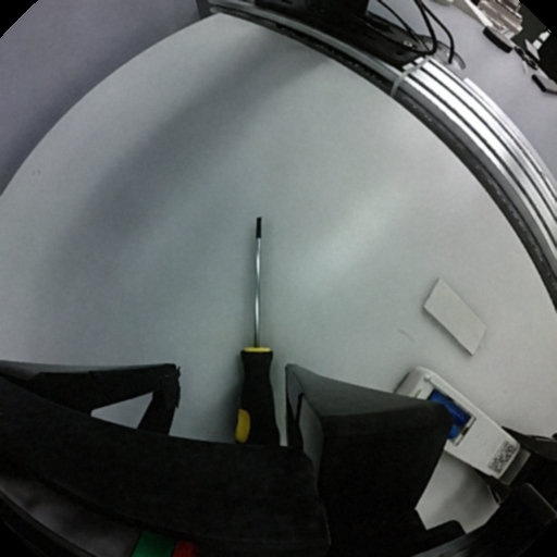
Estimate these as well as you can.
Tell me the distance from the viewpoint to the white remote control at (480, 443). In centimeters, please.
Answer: ~11 centimeters
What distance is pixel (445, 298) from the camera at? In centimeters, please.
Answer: ~14 centimeters
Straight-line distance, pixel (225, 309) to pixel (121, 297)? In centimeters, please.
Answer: ~7 centimeters
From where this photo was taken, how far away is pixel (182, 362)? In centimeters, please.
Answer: ~14 centimeters
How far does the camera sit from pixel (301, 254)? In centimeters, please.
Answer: ~15 centimeters
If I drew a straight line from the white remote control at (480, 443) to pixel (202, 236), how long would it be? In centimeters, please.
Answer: ~24 centimeters
